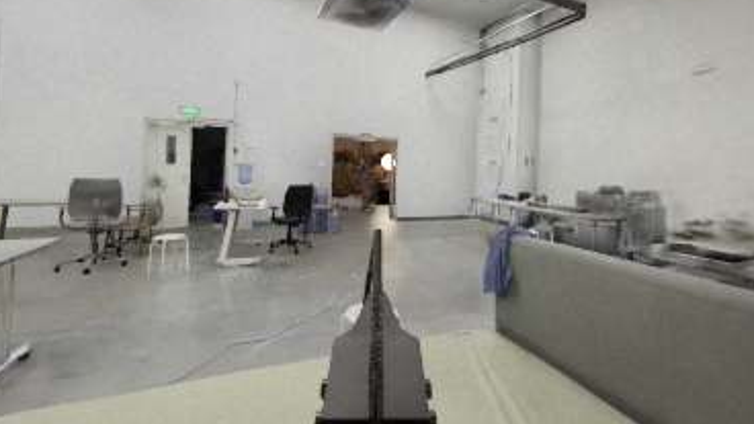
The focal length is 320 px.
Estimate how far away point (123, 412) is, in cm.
103.1
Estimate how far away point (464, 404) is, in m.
1.124
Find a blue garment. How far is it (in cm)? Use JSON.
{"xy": [500, 261], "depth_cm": 158.4}
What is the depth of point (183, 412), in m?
1.041
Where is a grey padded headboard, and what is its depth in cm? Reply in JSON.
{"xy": [724, 373], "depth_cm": 86.9}
